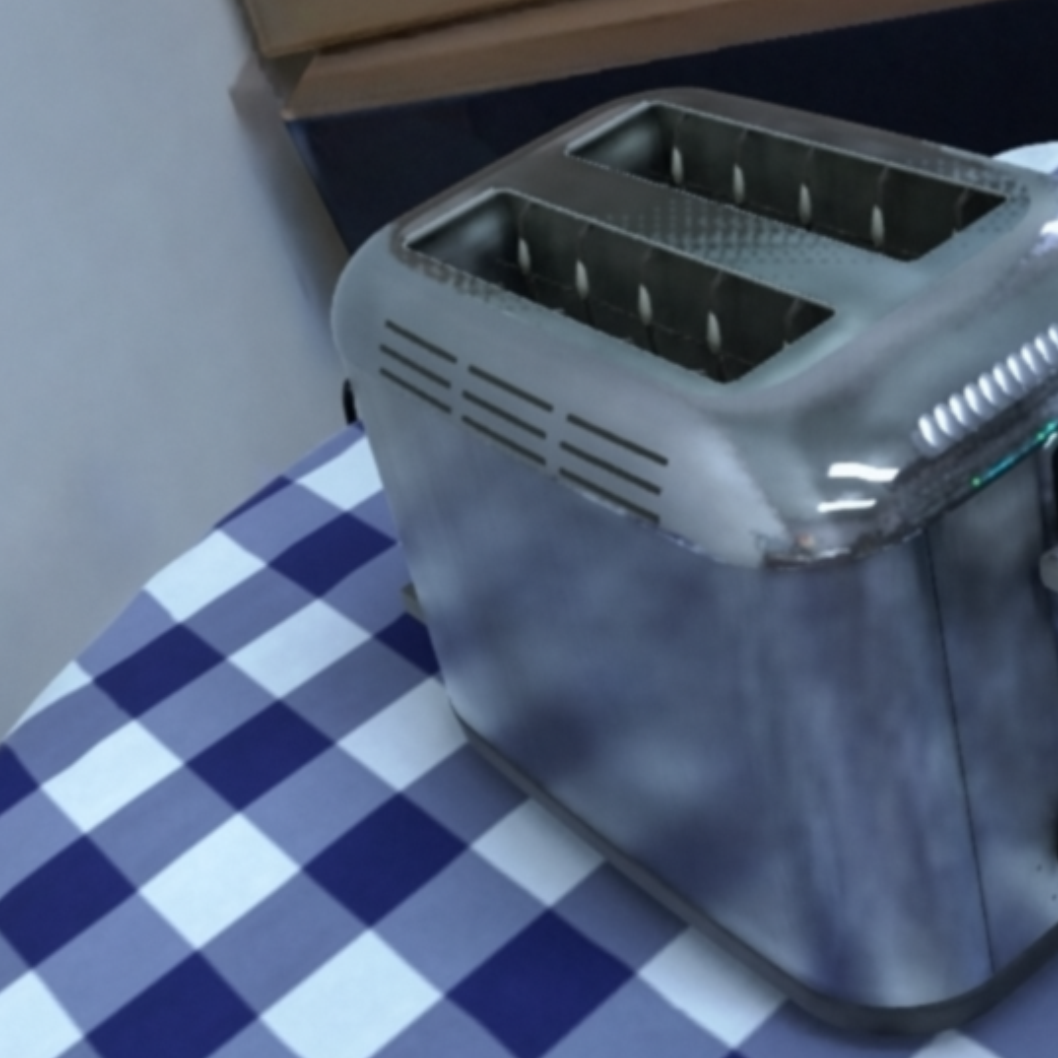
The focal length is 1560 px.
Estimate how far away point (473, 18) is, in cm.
108.7
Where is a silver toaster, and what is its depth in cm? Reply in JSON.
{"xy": [869, 420], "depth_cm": 32.4}
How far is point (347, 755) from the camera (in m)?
0.565
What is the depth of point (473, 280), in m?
0.402
